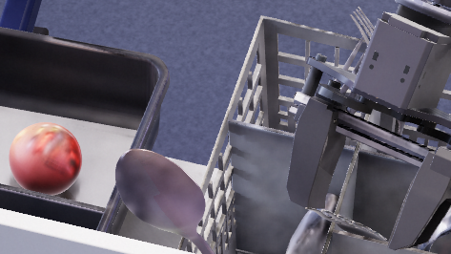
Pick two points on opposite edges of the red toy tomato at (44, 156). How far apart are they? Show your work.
Physical size ~ 4.2 cm
Endpoints: (9, 149), (81, 165)
Apparent size = sqrt((81 - 9)**2 + (165 - 149)**2) = 74 px
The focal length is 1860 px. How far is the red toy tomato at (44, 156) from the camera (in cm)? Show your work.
Depth = focal length * physical size / apparent size = 1860 * 4.2 / 74 = 105.6 cm
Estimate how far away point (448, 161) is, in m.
0.862
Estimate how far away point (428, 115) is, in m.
0.855
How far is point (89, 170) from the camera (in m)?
1.086
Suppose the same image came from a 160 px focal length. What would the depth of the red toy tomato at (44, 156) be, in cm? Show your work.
Depth = focal length * physical size / apparent size = 160 * 4.2 / 74 = 9.1 cm
